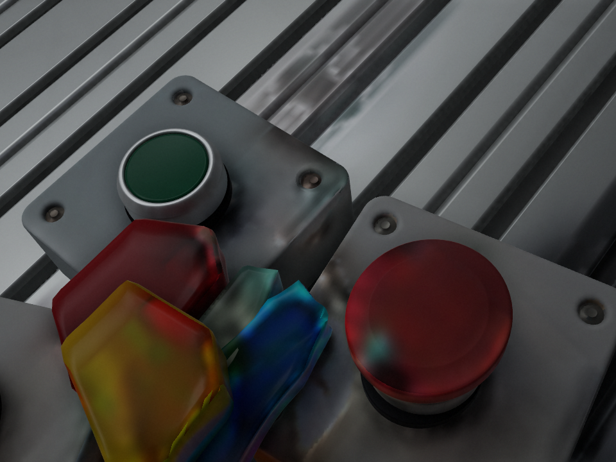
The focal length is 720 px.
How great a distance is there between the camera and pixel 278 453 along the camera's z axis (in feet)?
0.527

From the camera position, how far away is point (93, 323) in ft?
0.494

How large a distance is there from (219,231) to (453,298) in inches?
3.17

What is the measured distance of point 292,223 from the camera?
198 millimetres

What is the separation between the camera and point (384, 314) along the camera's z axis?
0.140 m

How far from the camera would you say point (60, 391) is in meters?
0.173

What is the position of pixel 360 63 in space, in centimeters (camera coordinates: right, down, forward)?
(2.2, -7.2, 31.2)

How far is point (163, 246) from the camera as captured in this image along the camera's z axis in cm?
17.1

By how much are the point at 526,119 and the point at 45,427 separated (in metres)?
0.208

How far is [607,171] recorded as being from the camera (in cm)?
26.9

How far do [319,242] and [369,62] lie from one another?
0.132 m

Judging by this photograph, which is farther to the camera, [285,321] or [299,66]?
[299,66]

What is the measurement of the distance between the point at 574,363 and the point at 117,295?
0.335ft

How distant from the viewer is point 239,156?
8.38 inches

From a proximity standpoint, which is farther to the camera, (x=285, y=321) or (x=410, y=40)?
(x=410, y=40)

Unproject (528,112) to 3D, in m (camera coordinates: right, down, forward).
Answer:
(0.087, -0.047, 0.287)

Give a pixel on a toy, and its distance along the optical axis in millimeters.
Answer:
[193,363], 144 millimeters

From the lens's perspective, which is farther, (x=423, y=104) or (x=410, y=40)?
(x=410, y=40)
